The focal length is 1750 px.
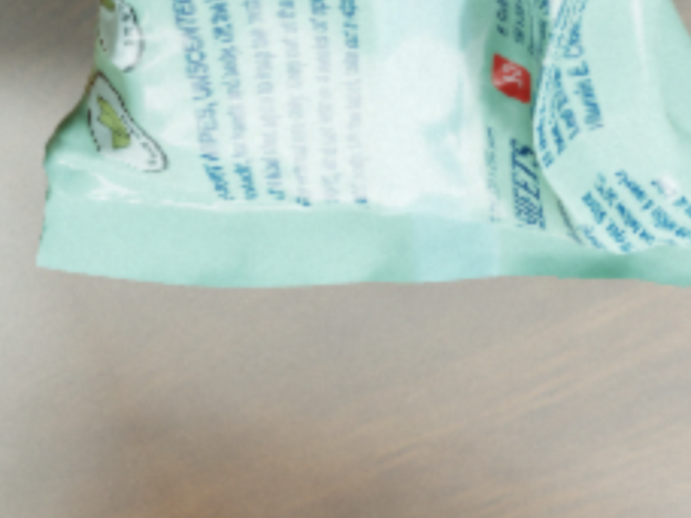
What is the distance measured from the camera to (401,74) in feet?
0.528

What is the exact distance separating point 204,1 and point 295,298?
9.7cm

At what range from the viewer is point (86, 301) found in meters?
0.257

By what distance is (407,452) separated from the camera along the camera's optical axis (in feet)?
0.899

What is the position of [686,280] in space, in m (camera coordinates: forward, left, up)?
(0.187, -0.037, -0.002)

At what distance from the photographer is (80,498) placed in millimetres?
307

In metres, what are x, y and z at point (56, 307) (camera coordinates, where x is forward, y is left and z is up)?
(0.260, 0.043, -0.007)

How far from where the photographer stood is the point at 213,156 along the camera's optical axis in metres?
0.173

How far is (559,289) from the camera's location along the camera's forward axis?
0.233 metres

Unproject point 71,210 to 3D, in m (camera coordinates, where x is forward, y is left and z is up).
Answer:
(0.197, 0.031, 0.005)

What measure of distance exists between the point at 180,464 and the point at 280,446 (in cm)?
2.1

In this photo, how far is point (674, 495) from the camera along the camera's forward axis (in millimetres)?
269

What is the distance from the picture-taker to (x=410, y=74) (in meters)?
0.161

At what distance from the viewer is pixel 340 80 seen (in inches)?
6.43

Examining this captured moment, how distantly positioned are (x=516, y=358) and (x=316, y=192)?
0.079m
